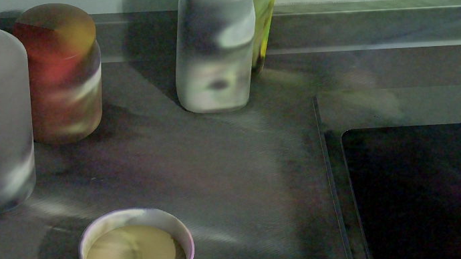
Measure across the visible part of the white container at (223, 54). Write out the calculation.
True size ≈ 8.5 cm
Edges: (176, 53), (252, 55)
Apparent size = √((252 − 176)² + (55 − 53)²) = 76 px
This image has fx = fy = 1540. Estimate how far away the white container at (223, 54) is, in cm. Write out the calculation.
Distance from the camera = focal length × true size / apparent size = 1540 × 8.5 / 76 = 172.2 cm
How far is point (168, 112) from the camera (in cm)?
174.5
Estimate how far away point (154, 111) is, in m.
1.745
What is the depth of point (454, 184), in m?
1.663
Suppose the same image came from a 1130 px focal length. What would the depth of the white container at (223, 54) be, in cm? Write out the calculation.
Distance from the camera = focal length × true size / apparent size = 1130 × 8.5 / 76 = 126.4 cm
